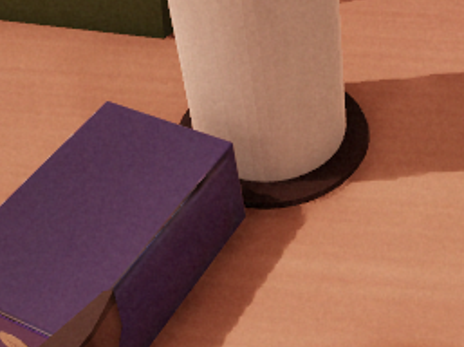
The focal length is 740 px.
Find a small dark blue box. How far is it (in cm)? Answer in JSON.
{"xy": [130, 210], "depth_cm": 26.8}
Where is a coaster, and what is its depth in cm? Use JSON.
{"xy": [358, 125], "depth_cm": 35.3}
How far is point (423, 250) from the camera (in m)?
0.31
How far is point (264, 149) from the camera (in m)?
0.32
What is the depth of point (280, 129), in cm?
30.8
